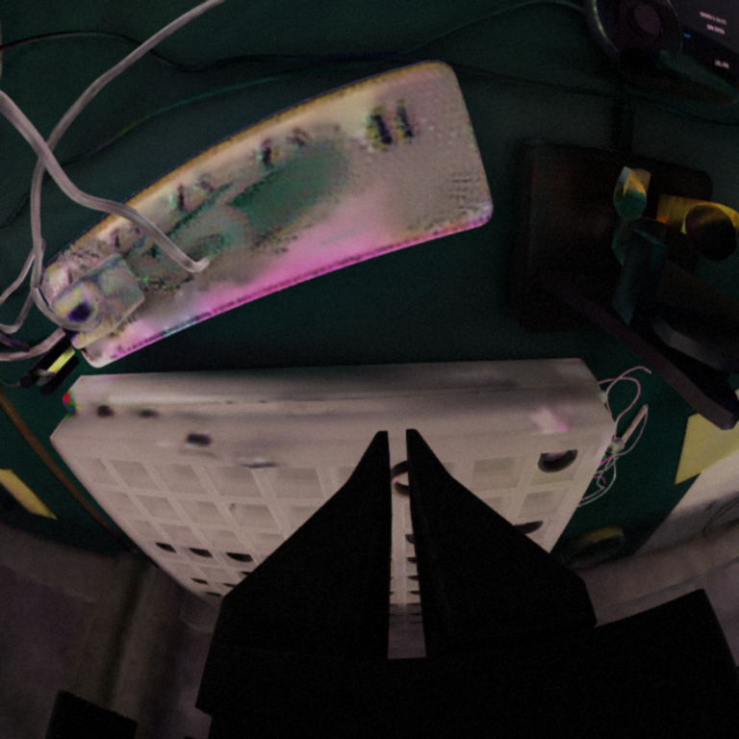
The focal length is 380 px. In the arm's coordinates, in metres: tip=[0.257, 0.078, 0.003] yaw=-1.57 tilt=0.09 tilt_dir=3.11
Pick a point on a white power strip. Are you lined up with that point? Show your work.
White power strip: at (300, 213)
Spot straight below the gripper: (389, 301)
Gap right in the picture ≈ -0.032 m
Gap up in the picture ≈ 0.058 m
Picture right, in the arm's axes = (cos(yaw), sin(yaw)) = (cos(-1.57), sin(-1.57)) = (0.001, -1.000)
Picture up, in the arm's axes = (-sin(yaw), cos(yaw)) = (1.000, 0.001)
Move = gap right × picture right + gap up × picture up = -0.032 × (0.001, -1.000) + 0.058 × (1.000, 0.001) = (0.058, 0.032) m
Goal = tip + move = (0.257, 0.078) + (0.058, 0.032) = (0.315, 0.110) m
Distance to move = √(0.058² + 0.032²) = 0.066 m
Lined up (within 0.02 m)? 0.066 ≥ 0.02, so no
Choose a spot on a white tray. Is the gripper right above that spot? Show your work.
White tray: at (449, 378)
Spot straight below the gripper: (389, 301)
Gap right in the picture ≈ 0.030 m
Gap up in the picture ≈ -0.040 m
Picture right, in the arm's axes = (cos(yaw), sin(yaw)) = (cos(-1.57), sin(-1.57)) = (0.001, -1.000)
Picture up, in the arm's axes = (-sin(yaw), cos(yaw)) = (1.000, 0.001)
Move = gap right × picture right + gap up × picture up = 0.030 × (0.001, -1.000) + (-0.040) × (1.000, 0.001) = (-0.040, -0.030) m
Goal = tip + move = (0.257, 0.078) + (-0.040, -0.030) = (0.217, 0.048) m
Distance to move = √((-0.040)² + (-0.030)²) = 0.050 m
Lined up (within 0.02 m)? 0.050 ≥ 0.02, so no
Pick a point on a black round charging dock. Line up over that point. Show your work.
Black round charging dock: at (617, 29)
Spot straight below the gripper: (389, 301)
Gap right in the picture ≈ 0.113 m
Gap up in the picture ≈ 0.144 m
Picture right, in the arm's axes = (cos(yaw), sin(yaw)) = (cos(-1.57), sin(-1.57)) = (0.001, -1.000)
Picture up, in the arm's axes = (-sin(yaw), cos(yaw)) = (1.000, 0.001)
Move = gap right × picture right + gap up × picture up = 0.113 × (0.001, -1.000) + 0.144 × (1.000, 0.001) = (0.144, -0.113) m
Goal = tip + move = (0.257, 0.078) + (0.144, -0.113) = (0.401, -0.035) m
Distance to move = √(0.144² + (-0.113)²) = 0.183 m
Already lined up (within 0.02 m)? 0.183 ≥ 0.02, so no
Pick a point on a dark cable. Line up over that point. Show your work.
Dark cable: at (525, 82)
Spot straight below the gripper: (389, 301)
Gap right in the picture ≈ 0.068 m
Gap up in the picture ≈ 0.111 m
Picture right, in the arm's axes = (cos(yaw), sin(yaw)) = (cos(-1.57), sin(-1.57)) = (0.001, -1.000)
Picture up, in the arm's axes = (-sin(yaw), cos(yaw)) = (1.000, 0.001)
Move = gap right × picture right + gap up × picture up = 0.068 × (0.001, -1.000) + 0.111 × (1.000, 0.001) = (0.111, -0.068) m
Goal = tip + move = (0.257, 0.078) + (0.111, -0.068) = (0.368, 0.010) m
Distance to move = √(0.111² + (-0.068)²) = 0.130 m
Already lined up (within 0.02 m)? 0.130 ≥ 0.02, so no
